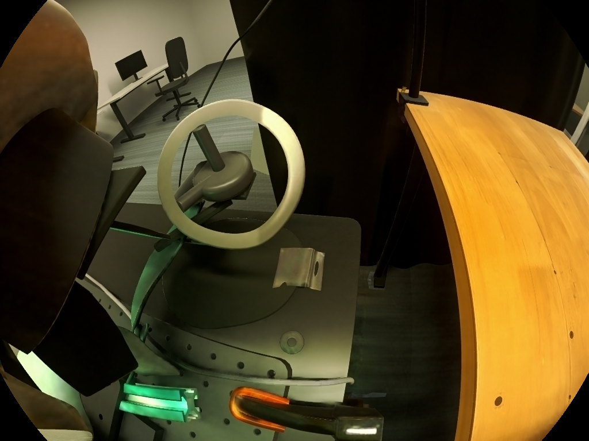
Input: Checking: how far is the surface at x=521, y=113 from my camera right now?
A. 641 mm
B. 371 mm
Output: B
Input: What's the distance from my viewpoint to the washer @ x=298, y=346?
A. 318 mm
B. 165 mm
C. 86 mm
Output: B
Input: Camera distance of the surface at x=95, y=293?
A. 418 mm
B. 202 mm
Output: B
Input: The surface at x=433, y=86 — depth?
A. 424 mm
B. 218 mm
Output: A
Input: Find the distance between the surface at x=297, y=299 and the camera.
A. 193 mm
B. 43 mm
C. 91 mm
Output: A
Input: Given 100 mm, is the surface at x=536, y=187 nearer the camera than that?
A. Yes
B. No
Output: B
